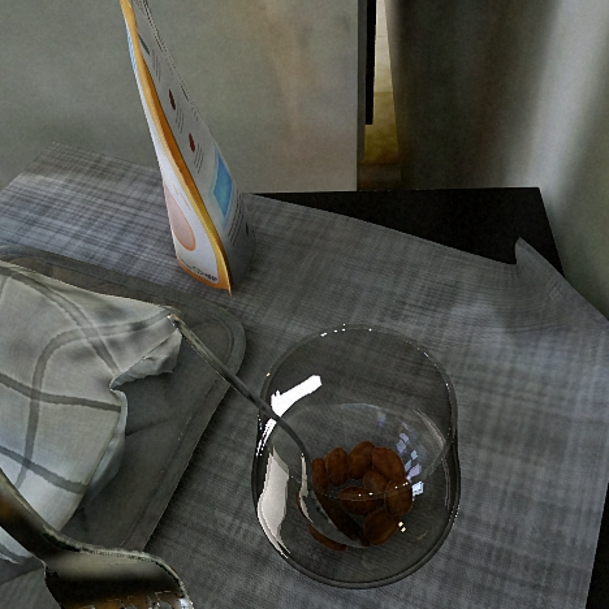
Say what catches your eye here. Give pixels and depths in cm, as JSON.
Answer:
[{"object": "silver spoon", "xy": [262, 405], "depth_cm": 19.6}, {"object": "clear glass cup", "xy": [375, 551], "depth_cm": 21.7}, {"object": "silver fork", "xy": [115, 579], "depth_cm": 10.6}]

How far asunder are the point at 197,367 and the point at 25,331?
9.6cm

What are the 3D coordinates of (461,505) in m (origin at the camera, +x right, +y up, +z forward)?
(0.078, -0.099, 0.293)

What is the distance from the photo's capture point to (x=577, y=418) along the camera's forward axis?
0.29m

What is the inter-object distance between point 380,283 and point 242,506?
163mm

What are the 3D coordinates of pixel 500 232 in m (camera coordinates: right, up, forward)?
(0.133, 0.049, 0.407)

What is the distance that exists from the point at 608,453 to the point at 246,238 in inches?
9.38

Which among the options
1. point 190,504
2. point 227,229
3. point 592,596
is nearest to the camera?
point 592,596

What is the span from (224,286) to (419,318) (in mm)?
123

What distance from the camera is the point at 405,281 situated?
0.38m

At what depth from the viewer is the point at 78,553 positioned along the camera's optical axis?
89 mm

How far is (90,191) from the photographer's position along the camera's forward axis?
0.46 meters

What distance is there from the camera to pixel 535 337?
13.26 inches

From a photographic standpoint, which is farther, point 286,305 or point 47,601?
point 286,305

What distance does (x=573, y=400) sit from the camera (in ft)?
0.98

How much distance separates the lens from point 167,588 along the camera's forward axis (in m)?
0.11

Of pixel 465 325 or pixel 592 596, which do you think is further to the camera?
pixel 465 325

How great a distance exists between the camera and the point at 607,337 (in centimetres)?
30.7
